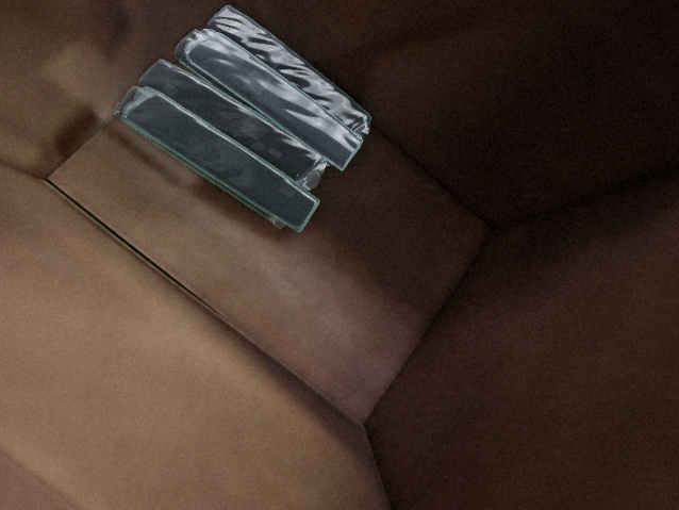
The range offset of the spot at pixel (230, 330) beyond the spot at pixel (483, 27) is 126 millimeters.
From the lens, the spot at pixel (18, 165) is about 356 millimeters away.
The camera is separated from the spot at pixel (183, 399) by 191 millimeters.
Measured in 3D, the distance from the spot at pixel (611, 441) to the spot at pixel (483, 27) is 313 millimeters.
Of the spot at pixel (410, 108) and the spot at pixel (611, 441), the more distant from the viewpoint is the spot at pixel (410, 108).
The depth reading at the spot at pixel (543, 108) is 269 millimeters.
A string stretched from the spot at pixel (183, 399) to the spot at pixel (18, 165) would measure 397 millimeters.
